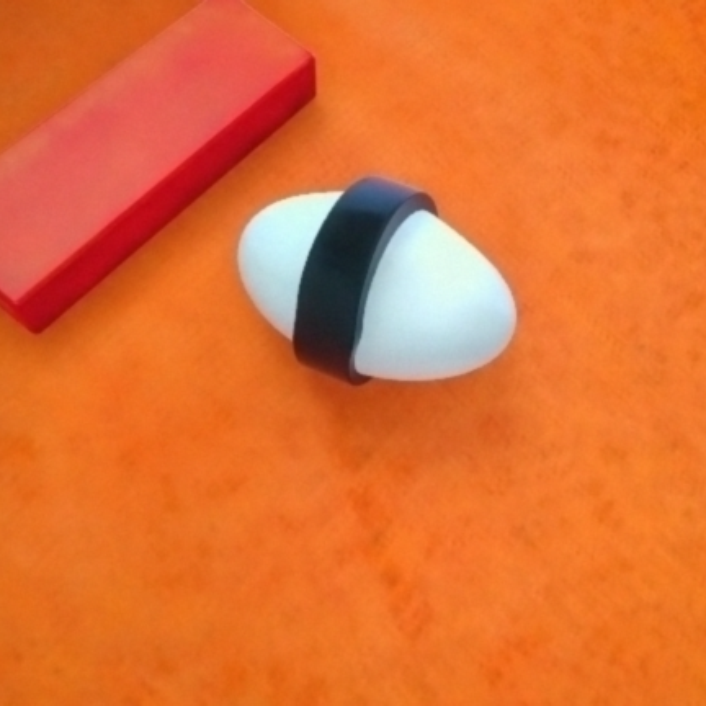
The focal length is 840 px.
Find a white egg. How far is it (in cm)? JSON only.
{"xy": [319, 260], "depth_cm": 15.0}
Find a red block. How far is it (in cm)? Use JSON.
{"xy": [206, 100], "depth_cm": 18.4}
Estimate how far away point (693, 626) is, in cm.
17.1
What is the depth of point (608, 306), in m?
0.20
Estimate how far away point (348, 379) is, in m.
0.16
